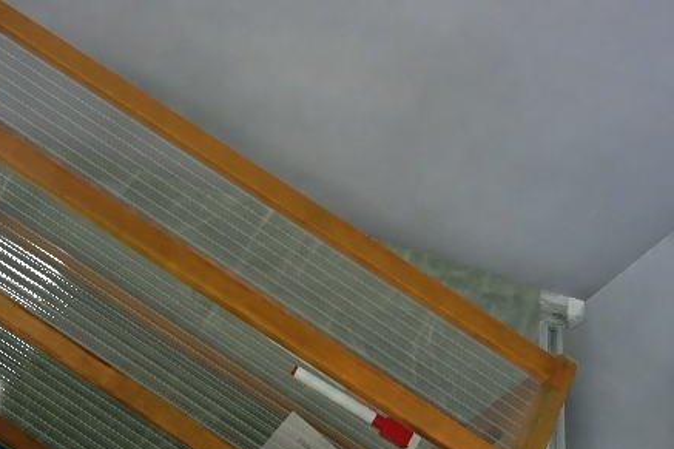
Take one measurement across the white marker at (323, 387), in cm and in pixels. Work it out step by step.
True size ≈ 7.3 cm
Opposite edges: (293, 369), (373, 418)
Size in the image = √((373 − 293)² + (418 − 369)²) = 94 px
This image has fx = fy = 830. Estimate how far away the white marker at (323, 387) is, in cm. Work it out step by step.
Depth = focal length × true size / size in the image = 830 × 7.3 / 94 = 64.5 cm
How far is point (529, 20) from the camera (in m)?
0.662
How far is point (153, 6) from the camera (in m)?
0.711
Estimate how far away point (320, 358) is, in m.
0.515
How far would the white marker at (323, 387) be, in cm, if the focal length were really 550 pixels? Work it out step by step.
Depth = focal length × true size / size in the image = 550 × 7.3 / 94 = 42.7 cm
